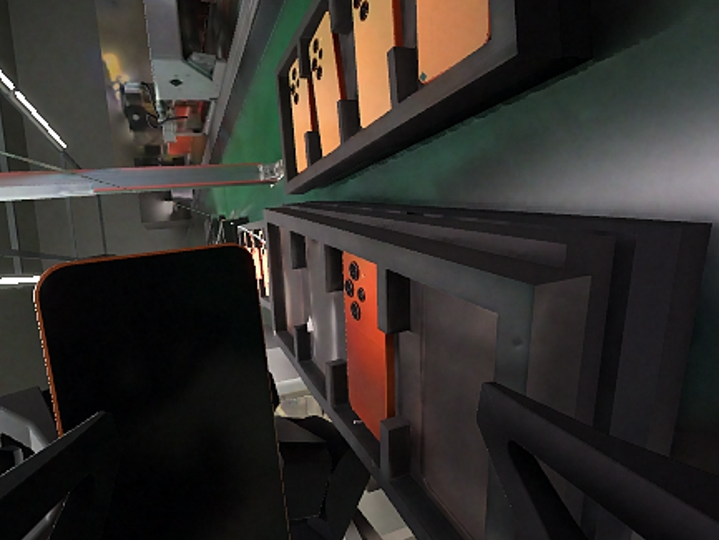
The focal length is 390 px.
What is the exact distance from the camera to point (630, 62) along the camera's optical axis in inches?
10.58

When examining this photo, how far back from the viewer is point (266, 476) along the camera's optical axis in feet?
0.534

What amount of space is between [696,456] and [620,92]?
0.223 m

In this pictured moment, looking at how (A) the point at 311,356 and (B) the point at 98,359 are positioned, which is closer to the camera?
(B) the point at 98,359

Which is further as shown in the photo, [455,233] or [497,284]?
[455,233]

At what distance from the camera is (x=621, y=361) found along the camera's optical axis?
0.226 metres

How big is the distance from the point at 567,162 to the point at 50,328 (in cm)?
32.9

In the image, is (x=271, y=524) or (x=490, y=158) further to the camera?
(x=490, y=158)

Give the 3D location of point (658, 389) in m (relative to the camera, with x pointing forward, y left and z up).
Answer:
(0.255, -0.166, -0.069)

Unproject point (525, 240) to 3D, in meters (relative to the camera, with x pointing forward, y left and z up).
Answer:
(0.221, -0.083, 0.015)

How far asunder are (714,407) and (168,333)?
0.968ft

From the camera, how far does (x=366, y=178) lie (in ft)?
1.875

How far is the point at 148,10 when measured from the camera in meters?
1.271

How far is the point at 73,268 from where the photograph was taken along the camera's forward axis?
11.1cm

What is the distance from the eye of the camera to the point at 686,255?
24.0 centimetres

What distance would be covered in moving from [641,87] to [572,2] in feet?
0.232

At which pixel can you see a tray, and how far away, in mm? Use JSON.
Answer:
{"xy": [636, 273], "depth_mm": 216}

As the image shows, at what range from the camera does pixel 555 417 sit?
88mm
